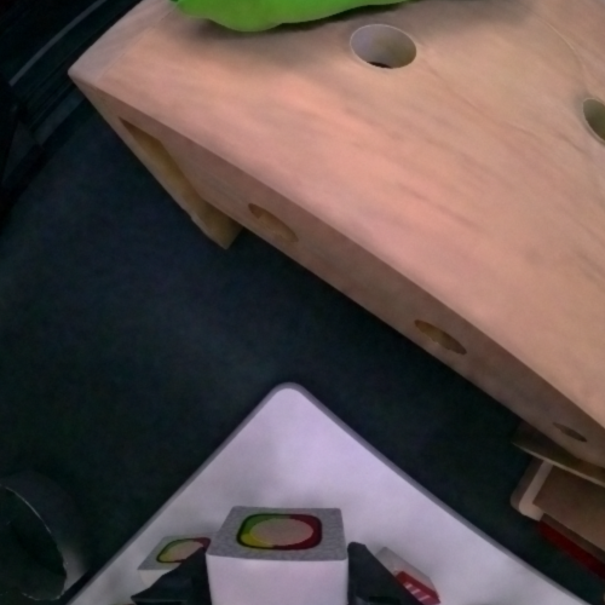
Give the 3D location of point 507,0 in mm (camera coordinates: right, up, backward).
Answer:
(50, 74, -60)

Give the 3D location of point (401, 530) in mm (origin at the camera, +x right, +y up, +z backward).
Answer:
(48, -113, -157)

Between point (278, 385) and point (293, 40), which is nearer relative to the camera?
point (293, 40)

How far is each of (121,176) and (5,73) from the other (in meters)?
0.210

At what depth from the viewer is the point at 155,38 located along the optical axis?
2.37 inches

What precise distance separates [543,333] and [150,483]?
0.192m

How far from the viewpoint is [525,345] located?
0.166 feet

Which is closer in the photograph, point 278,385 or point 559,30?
point 559,30

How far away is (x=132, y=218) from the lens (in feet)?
0.621

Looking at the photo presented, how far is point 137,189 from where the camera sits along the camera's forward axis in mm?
191

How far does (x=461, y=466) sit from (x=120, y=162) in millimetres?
255

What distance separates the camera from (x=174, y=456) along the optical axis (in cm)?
17.3

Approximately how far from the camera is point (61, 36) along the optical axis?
0.703ft

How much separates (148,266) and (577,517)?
0.245 metres

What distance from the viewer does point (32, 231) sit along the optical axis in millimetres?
191

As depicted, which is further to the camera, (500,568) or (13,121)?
(13,121)

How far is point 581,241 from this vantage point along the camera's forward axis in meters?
0.052
